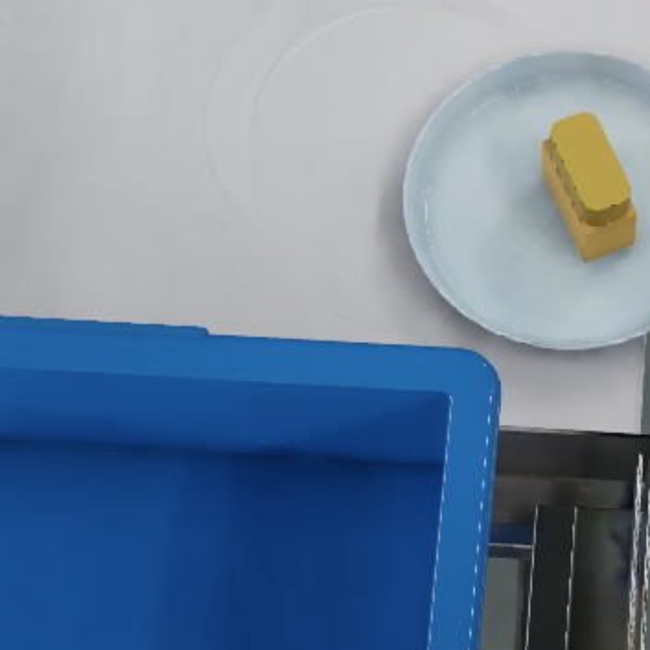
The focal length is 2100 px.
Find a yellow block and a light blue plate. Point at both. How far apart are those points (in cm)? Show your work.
Yellow block: pixel (575, 188), depth ≈ 111.9 cm
Light blue plate: pixel (498, 269), depth ≈ 115.9 cm
Gap in the image plane ≈ 6.2 cm
Depth gap = 115.9 − 111.9 = 4.0 cm
Straight-line distance = √(gap in the image plane² + depth gap²) = √(6.2² + 4.0²) = 7.4 cm
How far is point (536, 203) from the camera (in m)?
1.179
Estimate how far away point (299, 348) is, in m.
0.823
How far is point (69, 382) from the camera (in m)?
0.839
